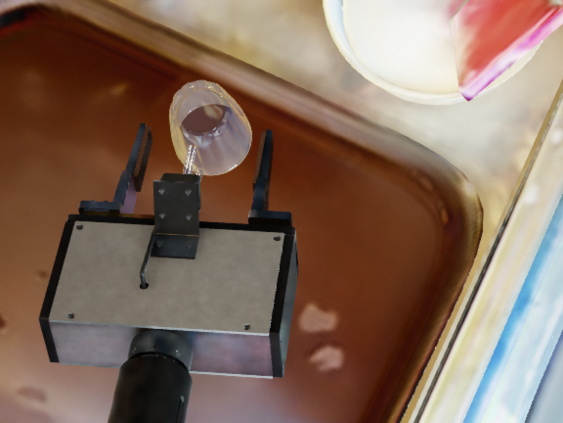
I'd like the distance from the camera to the clear glass cup @ column 202, row 111. Answer in m. It's roughly 1.037 m from the lens.
Estimate depth: the point at column 459, row 6. Answer in m. It's about 1.081 m away.
How far off is the point at column 125, row 339 from whoever took this picture in m? Depth: 0.938 m.
depth of the point at column 473, row 79
Answer in m. Roughly 1.001 m from the viewpoint.
